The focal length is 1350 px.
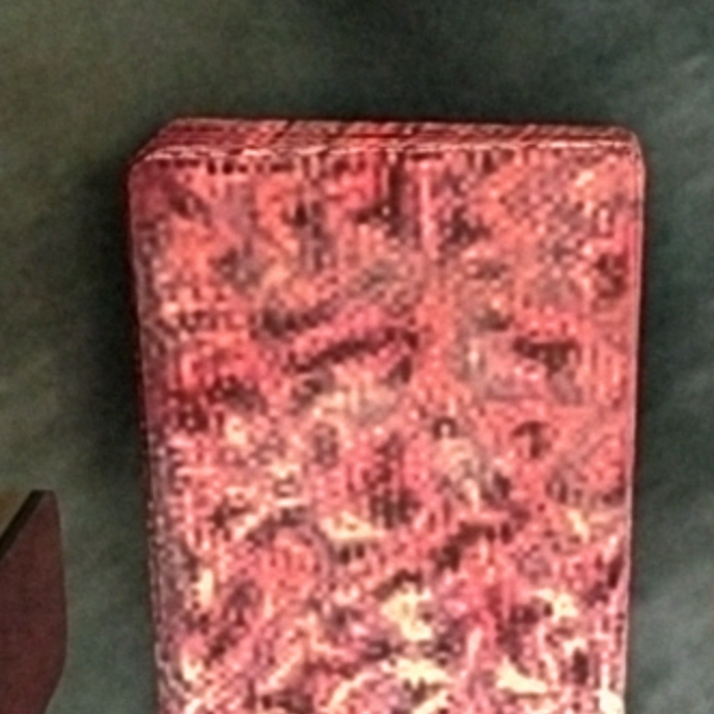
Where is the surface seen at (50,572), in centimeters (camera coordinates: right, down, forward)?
(-3.3, 2.3, 14.7)

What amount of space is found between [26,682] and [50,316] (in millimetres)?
52

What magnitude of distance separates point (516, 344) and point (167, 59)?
5.4 cm

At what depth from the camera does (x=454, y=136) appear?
0.530 ft

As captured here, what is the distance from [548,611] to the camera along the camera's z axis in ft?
0.56

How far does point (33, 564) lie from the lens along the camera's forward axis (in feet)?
0.46

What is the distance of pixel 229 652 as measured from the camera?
0.568 feet

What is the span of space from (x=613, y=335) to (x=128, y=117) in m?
0.07

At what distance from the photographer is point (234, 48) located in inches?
6.43

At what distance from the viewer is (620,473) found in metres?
0.17

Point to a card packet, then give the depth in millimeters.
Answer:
(387, 413), 164 millimeters

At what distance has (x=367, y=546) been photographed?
16.9 centimetres

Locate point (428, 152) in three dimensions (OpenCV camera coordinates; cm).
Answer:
(0.8, -2.4, 15.5)

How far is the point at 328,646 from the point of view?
173 millimetres

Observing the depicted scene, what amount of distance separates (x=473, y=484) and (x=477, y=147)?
41mm
